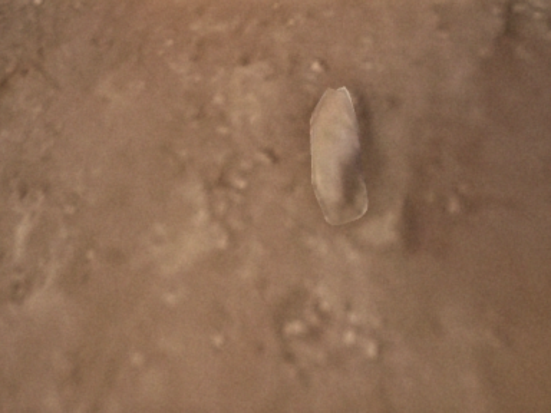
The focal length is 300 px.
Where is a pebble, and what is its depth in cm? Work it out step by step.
Location: (329, 148)
Edge pixels: (326, 90), (344, 223)
Size in the image = √((344 - 326)² + (223 - 90)²) = 134 px
Actual size ≈ 3.5 cm
Depth = focal length × actual size / size in the image = 300 × 3.5 / 134 = 7.8 cm
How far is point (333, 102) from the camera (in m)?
0.078
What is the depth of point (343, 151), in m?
0.074
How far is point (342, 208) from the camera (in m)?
0.075
